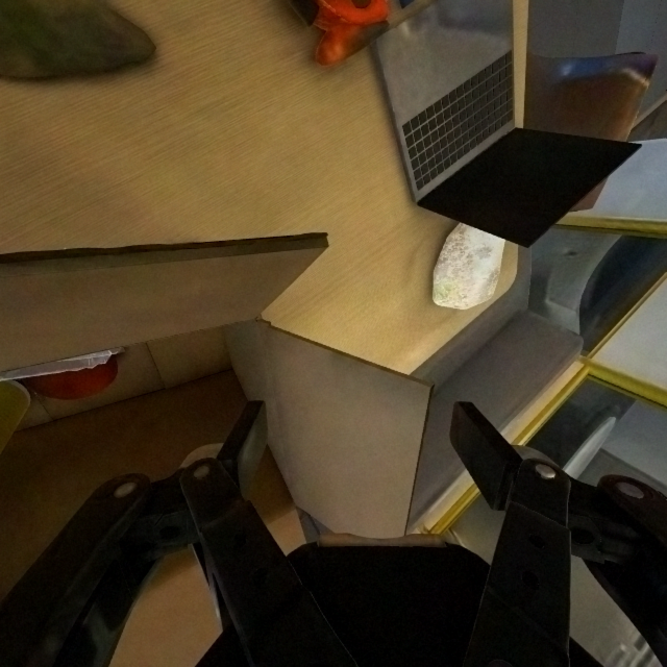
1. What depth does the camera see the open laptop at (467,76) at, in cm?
roughly 44.4cm
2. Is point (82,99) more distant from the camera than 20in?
no
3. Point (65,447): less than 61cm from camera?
yes
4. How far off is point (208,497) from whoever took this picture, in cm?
roughly 7.1cm
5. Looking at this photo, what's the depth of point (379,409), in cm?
roughly 13.5cm
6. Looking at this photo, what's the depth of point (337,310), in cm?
roughly 51.9cm
